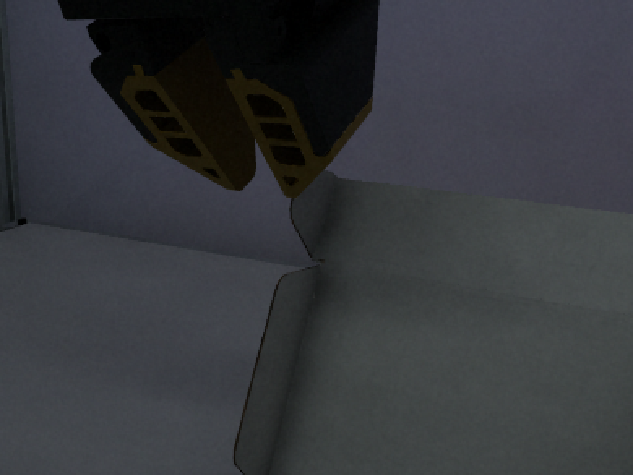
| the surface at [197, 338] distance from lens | 54.6 centimetres |
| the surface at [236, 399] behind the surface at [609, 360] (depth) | 19.1 centimetres |
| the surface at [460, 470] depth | 27.3 centimetres |
